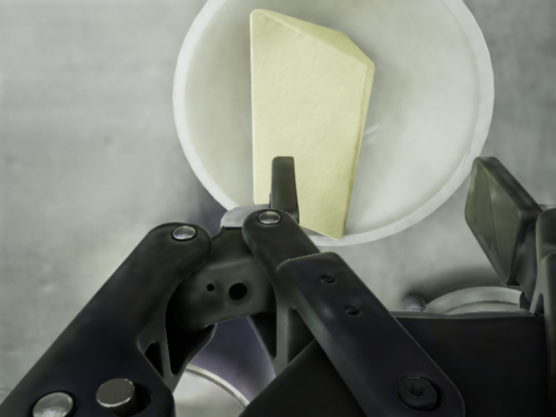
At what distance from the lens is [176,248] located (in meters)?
0.112

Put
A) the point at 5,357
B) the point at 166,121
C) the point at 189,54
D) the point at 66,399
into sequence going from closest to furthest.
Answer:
the point at 66,399 → the point at 189,54 → the point at 166,121 → the point at 5,357

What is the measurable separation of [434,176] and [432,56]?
0.047 meters

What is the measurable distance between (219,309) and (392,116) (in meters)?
0.149

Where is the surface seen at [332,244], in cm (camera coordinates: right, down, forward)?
(2.2, 1.5, 22.9)

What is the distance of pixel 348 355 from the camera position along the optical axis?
8.0cm

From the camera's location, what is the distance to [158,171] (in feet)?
0.919

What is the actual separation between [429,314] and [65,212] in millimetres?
242

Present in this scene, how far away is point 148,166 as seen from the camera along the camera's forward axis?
27.9 centimetres

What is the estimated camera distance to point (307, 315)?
0.091 meters

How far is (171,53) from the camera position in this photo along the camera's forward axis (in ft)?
0.819

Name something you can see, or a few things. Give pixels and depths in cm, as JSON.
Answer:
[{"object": "yellow sponge", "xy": [289, 90], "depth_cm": 19.9}]

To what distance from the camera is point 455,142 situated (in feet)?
0.700

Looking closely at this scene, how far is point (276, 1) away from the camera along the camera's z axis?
21.4 cm

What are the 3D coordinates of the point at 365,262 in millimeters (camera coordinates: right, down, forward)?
(47, 29, 297)

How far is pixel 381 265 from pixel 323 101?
0.122 metres

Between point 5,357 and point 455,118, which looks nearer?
point 455,118

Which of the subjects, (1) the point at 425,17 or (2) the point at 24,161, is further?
(2) the point at 24,161
